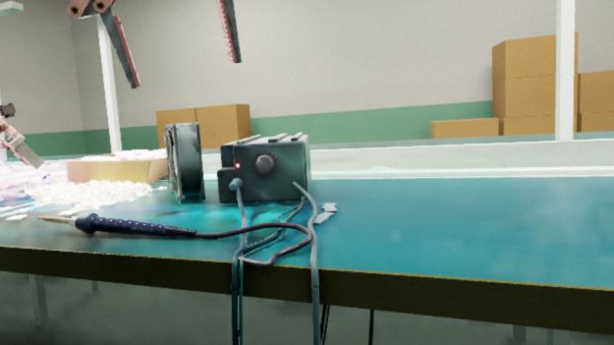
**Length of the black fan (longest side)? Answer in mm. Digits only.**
113

